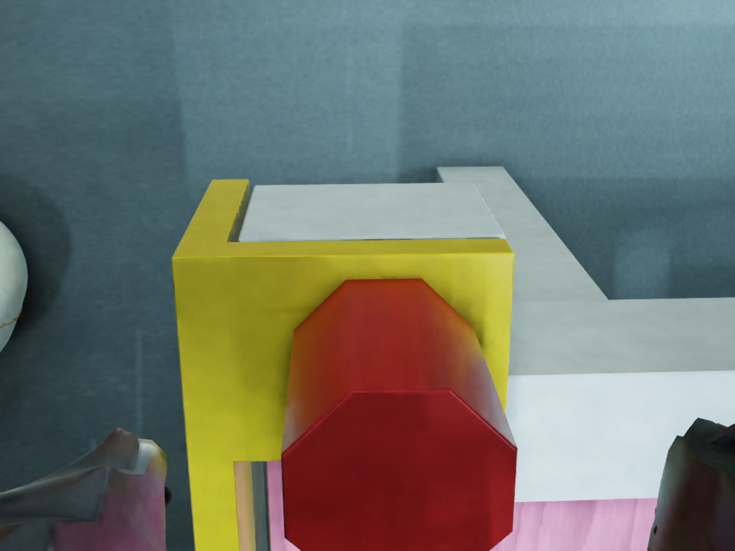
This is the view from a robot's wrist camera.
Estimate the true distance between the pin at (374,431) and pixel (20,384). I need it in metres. 0.206 m or so.
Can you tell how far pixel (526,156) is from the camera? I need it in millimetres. Roughly 248 mm from the viewpoint.
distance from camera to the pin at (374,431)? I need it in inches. About 3.3 in from the camera.
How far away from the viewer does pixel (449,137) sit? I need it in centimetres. Around 24.6 cm.
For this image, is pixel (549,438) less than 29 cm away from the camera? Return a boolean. True
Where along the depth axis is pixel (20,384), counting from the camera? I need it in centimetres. Its depth is about 26.4 cm.
